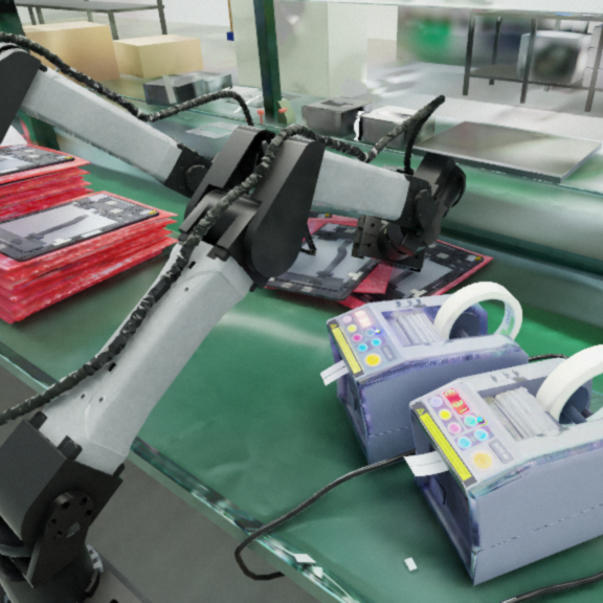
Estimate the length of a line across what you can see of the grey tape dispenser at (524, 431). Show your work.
Real span ≈ 16.8 cm
Edges: (500, 369), (571, 547)
Span in pixels = √((571 − 500)² + (547 − 369)²) = 192 px
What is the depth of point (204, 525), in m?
1.38
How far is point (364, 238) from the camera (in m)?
0.82
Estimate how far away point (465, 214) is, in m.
1.15
